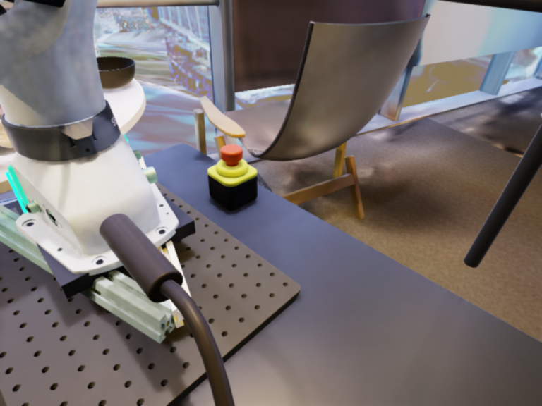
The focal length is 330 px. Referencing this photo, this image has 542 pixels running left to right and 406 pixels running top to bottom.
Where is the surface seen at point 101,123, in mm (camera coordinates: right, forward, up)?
(-204, 403, 96)

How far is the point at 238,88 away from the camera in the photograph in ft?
6.242

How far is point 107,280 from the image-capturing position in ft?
1.278

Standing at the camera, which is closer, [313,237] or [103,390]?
[103,390]

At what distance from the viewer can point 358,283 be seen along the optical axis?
47.4 centimetres

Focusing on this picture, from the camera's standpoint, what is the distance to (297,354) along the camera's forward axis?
38.4 centimetres

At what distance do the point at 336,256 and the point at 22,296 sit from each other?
0.428m

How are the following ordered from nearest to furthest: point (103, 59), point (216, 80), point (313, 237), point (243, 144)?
1. point (313, 237)
2. point (103, 59)
3. point (243, 144)
4. point (216, 80)

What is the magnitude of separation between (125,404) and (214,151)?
6.640ft

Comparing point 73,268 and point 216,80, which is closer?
point 73,268

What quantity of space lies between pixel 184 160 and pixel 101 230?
42.1cm

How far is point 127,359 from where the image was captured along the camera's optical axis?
360mm

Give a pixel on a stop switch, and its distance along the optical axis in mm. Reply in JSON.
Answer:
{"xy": [237, 185], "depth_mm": 573}

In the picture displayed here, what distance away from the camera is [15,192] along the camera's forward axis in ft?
1.410

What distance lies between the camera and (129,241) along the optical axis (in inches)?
12.59

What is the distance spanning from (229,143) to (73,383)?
1.834 m

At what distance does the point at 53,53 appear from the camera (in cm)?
34.0

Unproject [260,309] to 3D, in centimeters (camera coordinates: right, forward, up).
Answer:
(-1.4, 41.7, -13.3)
